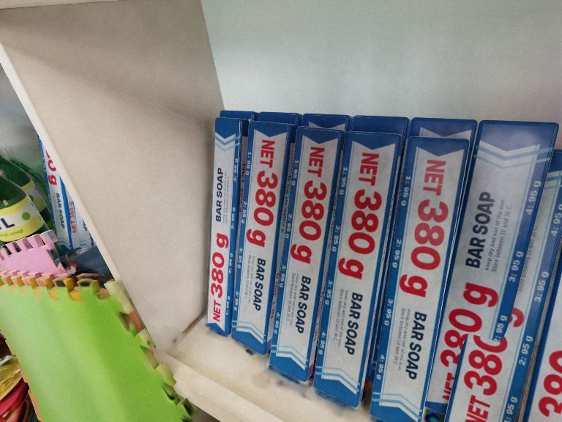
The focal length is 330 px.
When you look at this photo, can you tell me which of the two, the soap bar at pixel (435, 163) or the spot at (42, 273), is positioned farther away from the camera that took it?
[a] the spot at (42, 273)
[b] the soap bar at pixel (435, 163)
[a] the spot at (42, 273)
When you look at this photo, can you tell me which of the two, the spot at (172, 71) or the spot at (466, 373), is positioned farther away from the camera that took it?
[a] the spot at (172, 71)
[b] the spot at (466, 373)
[a] the spot at (172, 71)
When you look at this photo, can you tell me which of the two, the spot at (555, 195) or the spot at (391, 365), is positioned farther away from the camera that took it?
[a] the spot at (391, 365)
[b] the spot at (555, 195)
[a] the spot at (391, 365)
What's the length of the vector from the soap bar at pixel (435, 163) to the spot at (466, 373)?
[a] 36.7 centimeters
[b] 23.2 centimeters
[b] 23.2 centimeters
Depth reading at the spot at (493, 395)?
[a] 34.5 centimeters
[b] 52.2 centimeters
[a] 34.5 centimeters
